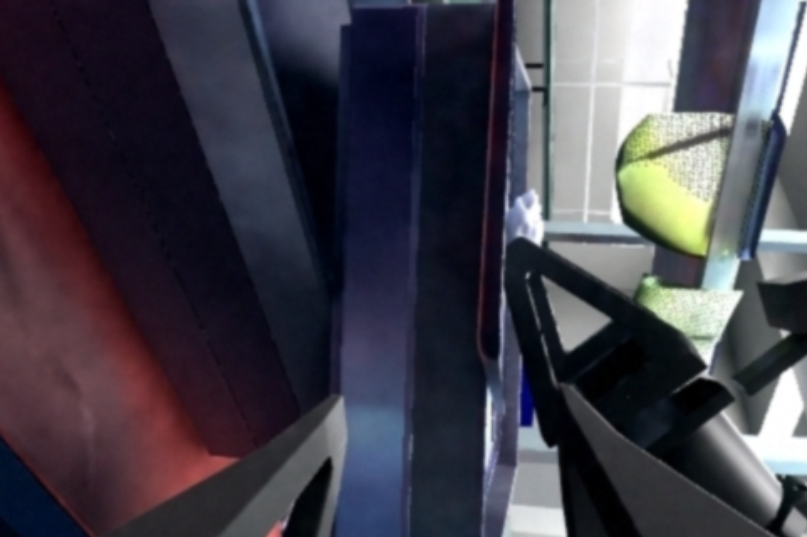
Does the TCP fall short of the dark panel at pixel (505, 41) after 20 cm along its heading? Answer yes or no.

No.

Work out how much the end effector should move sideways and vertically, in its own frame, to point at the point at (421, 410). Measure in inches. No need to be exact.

It's 1 in left and 4 in down.

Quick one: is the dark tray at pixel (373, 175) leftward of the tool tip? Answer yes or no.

Yes.

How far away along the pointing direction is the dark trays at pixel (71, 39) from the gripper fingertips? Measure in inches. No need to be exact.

Something like 5 in.

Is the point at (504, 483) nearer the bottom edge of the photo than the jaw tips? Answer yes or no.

Yes.

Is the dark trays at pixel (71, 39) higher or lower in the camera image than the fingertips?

The dark trays at pixel (71, 39) is higher in the camera image.

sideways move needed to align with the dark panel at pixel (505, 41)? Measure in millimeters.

Just about 16 mm right.

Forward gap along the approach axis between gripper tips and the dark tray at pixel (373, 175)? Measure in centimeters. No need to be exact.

Approximately 15 cm.

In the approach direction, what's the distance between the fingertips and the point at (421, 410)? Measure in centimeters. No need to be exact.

It's 11 cm.

